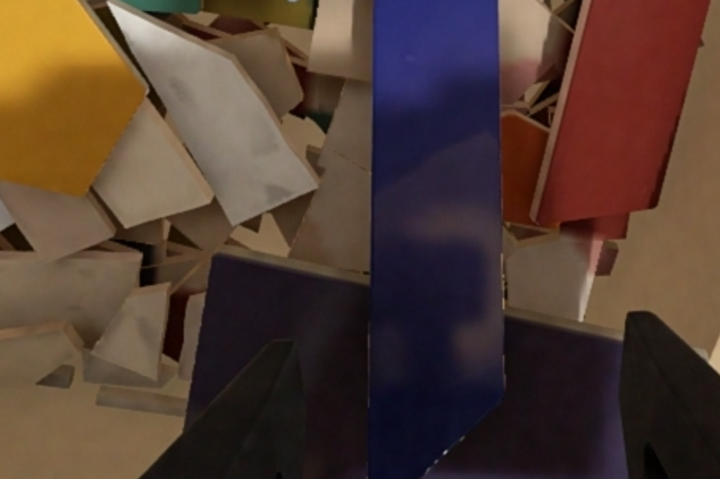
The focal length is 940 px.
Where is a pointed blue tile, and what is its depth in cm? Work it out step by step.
Location: (413, 338)
Edges: (371, 212), (502, 214)
Size in pixels = √((502 − 371)² + (214 − 212)²) = 131 px
Physical size ≈ 2.2 cm
Depth = focal length × physical size / size in pixels = 940 × 2.2 / 131 = 15.8 cm
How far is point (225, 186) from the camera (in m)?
0.22
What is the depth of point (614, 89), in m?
0.19
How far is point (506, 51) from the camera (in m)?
0.20
